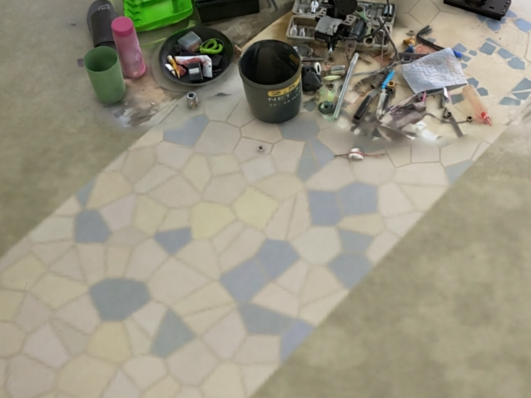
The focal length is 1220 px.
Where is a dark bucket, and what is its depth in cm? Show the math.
Location: (263, 83)
Opposite edges: (269, 39), (272, 123)
Span in the image = sqrt((272 - 269)**2 + (123 - 39)**2) = 84 px
Real span ~ 22.9 cm
Depth = focal length * real span / span in the image = 1220 * 22.9 / 84 = 332.6 cm
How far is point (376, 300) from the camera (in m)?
3.007
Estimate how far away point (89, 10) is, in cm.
360.6
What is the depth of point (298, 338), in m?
2.945
